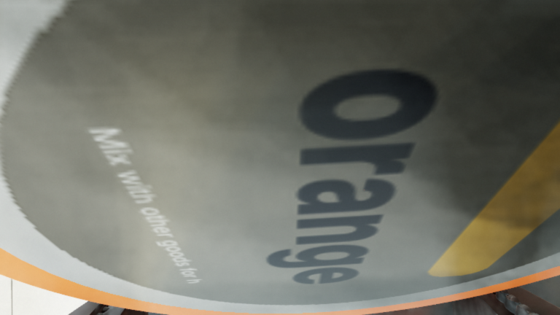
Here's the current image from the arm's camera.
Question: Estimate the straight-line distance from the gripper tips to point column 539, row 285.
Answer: About 0.068 m.

